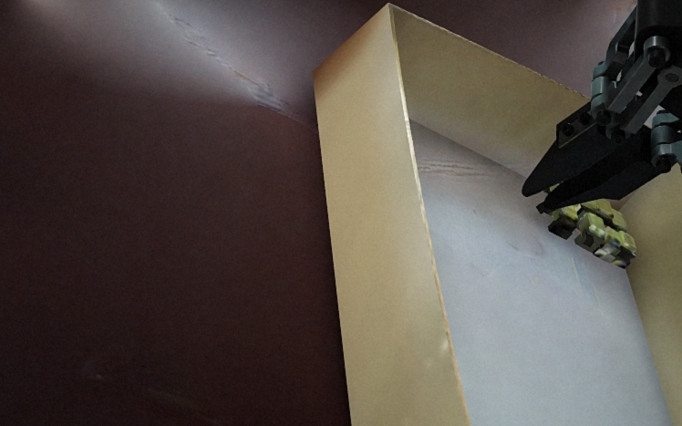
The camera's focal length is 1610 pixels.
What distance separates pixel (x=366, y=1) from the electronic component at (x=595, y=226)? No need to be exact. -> about 16cm
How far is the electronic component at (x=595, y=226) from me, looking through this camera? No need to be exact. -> about 71cm
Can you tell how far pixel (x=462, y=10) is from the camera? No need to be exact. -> about 79cm
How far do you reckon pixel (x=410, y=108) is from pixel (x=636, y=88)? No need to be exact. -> about 12cm
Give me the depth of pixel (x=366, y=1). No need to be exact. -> about 78cm
